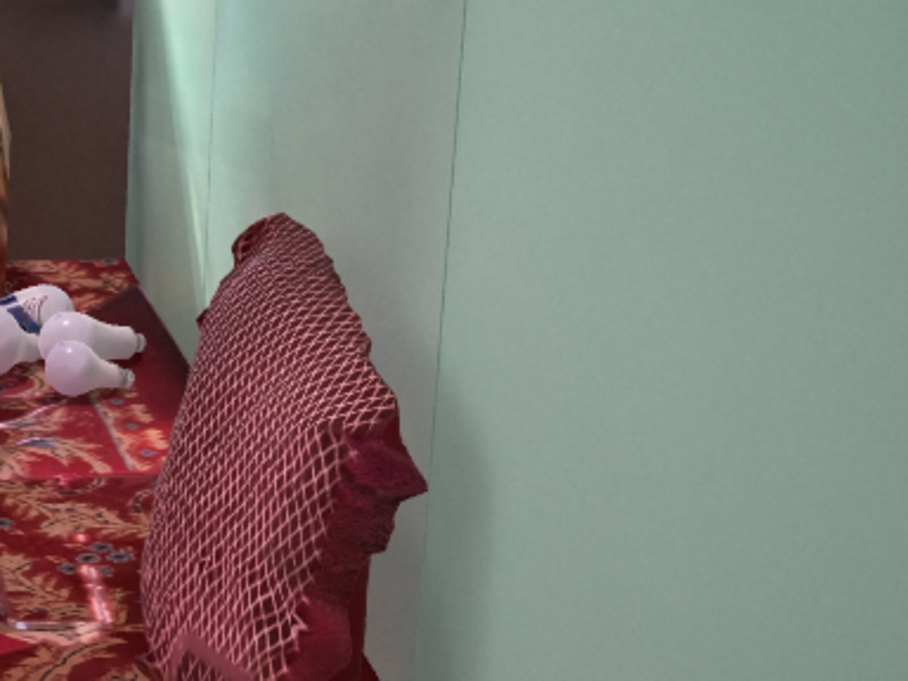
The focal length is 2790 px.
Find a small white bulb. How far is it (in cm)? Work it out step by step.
Location: (88, 374)
Endpoints: (74, 396), (97, 357)
Size in pixels = sqrt((97 - 74)**2 + (396 - 357)**2) = 45 px
Real size ~ 5.2 cm
Distance from the camera = focal length * real size / size in pixels = 2790 * 5.2 / 45 = 322.4 cm
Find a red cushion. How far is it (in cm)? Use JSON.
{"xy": [280, 469], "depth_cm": 222.2}
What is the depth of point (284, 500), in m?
2.208
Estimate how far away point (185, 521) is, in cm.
238.4
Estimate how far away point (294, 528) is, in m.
2.196
